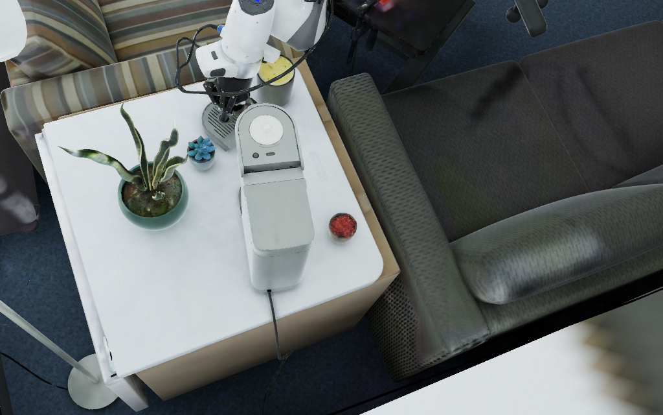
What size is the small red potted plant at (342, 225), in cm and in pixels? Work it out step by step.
Real span ≈ 6.6 cm
Opposite edges: (342, 212), (342, 243)
Span in the image = 243 - 212 = 31 px
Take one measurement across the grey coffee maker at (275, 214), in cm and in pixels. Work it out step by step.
Real span ≈ 38.8 cm
Opposite edges: (259, 103), (287, 289)
Span in the image = sqrt((287 - 259)^2 + (289 - 103)^2) = 188 px
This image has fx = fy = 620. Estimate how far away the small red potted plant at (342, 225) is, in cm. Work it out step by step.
Depth = focal length * real span / span in the image = 620 * 6.6 / 31 = 132.0 cm
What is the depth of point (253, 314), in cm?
131.0
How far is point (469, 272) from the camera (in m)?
1.410
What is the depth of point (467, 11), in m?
2.426
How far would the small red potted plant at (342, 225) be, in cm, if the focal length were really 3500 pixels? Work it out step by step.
Depth = focal length * real span / span in the image = 3500 * 6.6 / 31 = 745.2 cm
